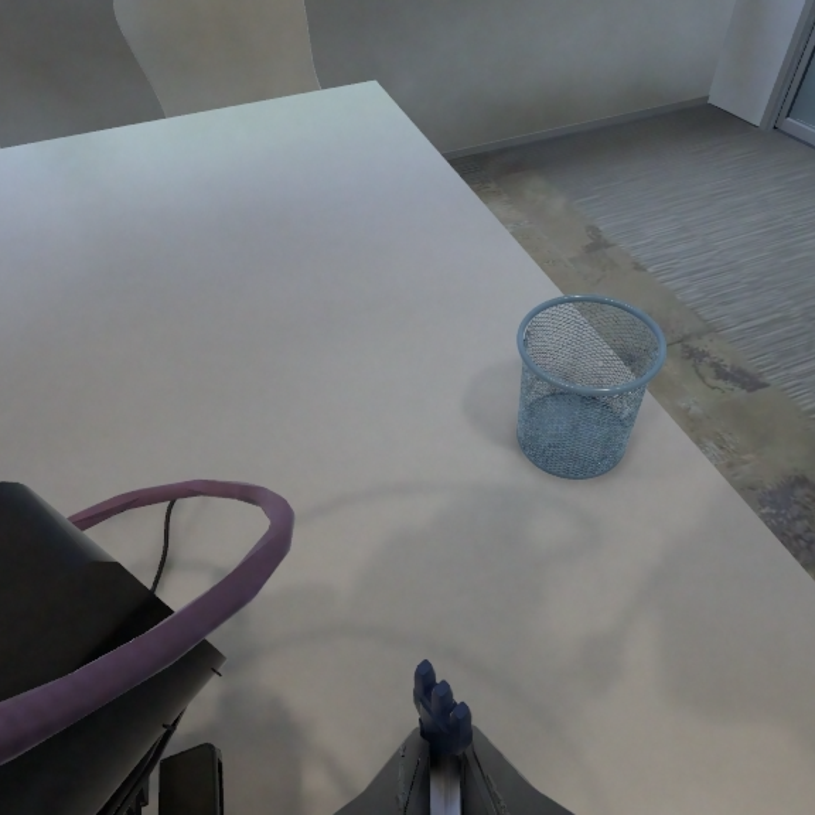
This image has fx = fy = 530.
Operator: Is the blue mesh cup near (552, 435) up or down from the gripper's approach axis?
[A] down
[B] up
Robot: [A]
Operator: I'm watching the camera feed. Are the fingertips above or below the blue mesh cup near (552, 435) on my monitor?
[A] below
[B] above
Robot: [A]
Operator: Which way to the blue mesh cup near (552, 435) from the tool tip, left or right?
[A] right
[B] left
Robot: [A]
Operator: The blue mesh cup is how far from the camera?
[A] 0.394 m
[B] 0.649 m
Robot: [A]
